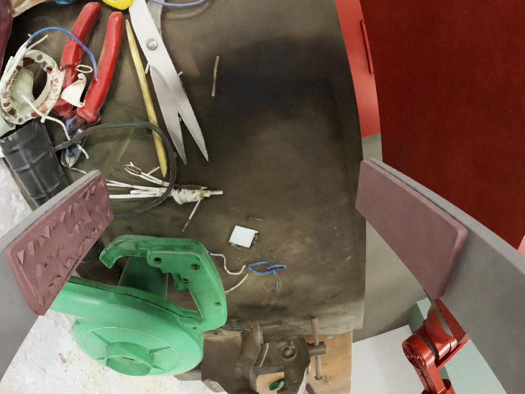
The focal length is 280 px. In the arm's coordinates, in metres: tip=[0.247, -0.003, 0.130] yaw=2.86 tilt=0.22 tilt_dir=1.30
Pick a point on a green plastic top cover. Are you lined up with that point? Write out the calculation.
Green plastic top cover: at (100, 316)
Where the gripper would land: (231, 78)
Gap right in the image ≈ -0.147 m
Gap up in the image ≈ -0.181 m
Image right, in the arm's axes = (cos(yaw), sin(yaw)) = (cos(2.86), sin(2.86)) = (-0.961, 0.278)
Image up, in the arm's axes = (-sin(yaw), cos(yaw)) = (-0.278, -0.961)
Move = gap right × image right + gap up × image up = -0.147 × (-0.961, 0.278) + (-0.181) × (-0.278, -0.961) = (0.192, 0.133) m
Goal = tip + move = (0.247, -0.003) + (0.192, 0.133) = (0.439, 0.130) m
Distance to move = √(0.192² + 0.133²) = 0.234 m
Lined up (within 0.02 m)? 0.234 ≥ 0.02, so no
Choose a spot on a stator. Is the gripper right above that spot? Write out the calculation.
Stator: at (8, 95)
Where the gripper would land: (231, 78)
Gap right in the image ≈ -0.221 m
Gap up in the image ≈ 0.034 m (measured in the arm's xy plane; from this camera angle, the point appears below the landing spot)
Image right, in the arm's axes = (cos(yaw), sin(yaw)) = (cos(2.86), sin(2.86)) = (-0.961, 0.278)
Image up, in the arm's axes = (-sin(yaw), cos(yaw)) = (-0.278, -0.961)
Move = gap right × image right + gap up × image up = -0.221 × (-0.961, 0.278) + 0.034 × (-0.278, -0.961) = (0.203, -0.094) m
Goal = tip + move = (0.247, -0.003) + (0.203, -0.094) = (0.450, -0.097) m
Distance to move = √(0.203² + (-0.094)²) = 0.224 m
Lined up (within 0.02 m)? 0.224 ≥ 0.02, so no
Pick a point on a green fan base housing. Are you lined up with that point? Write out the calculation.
Green fan base housing: at (139, 276)
Where the gripper would land: (231, 78)
Gap right in the image ≈ -0.140 m
Gap up in the image ≈ -0.234 m
Image right, in the arm's axes = (cos(yaw), sin(yaw)) = (cos(2.86), sin(2.86)) = (-0.961, 0.278)
Image up, in the arm's axes = (-sin(yaw), cos(yaw)) = (-0.278, -0.961)
Move = gap right × image right + gap up × image up = -0.140 × (-0.961, 0.278) + (-0.234) × (-0.278, -0.961) = (0.200, 0.186) m
Goal = tip + move = (0.247, -0.003) + (0.200, 0.186) = (0.447, 0.183) m
Distance to move = √(0.200² + 0.186²) = 0.273 m
Lined up (within 0.02 m)? 0.273 ≥ 0.02, so no
